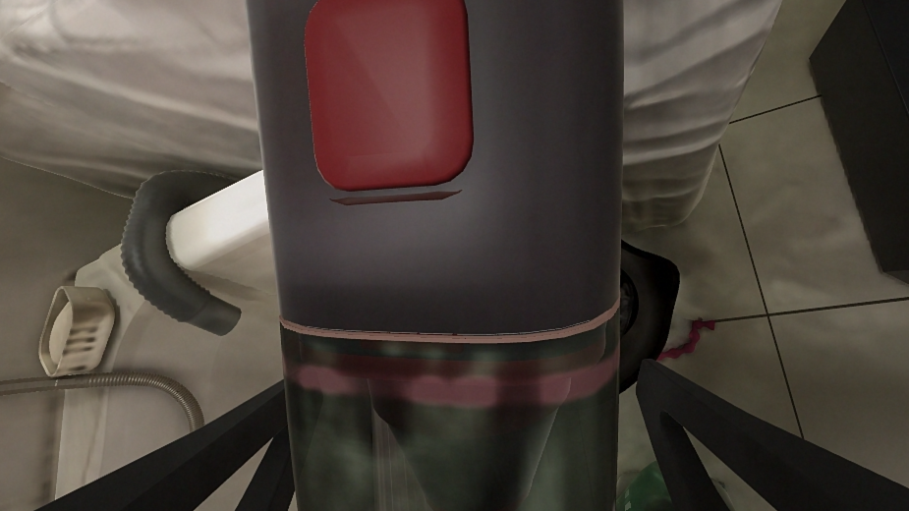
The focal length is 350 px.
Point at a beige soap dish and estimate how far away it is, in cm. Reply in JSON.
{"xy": [90, 330], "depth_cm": 32.0}
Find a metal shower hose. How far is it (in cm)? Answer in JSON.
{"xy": [31, 382], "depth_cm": 31.0}
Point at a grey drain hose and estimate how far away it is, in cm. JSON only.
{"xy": [215, 316], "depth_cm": 31.4}
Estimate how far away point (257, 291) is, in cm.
36.2
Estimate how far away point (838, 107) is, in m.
0.711
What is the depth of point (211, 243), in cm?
27.4
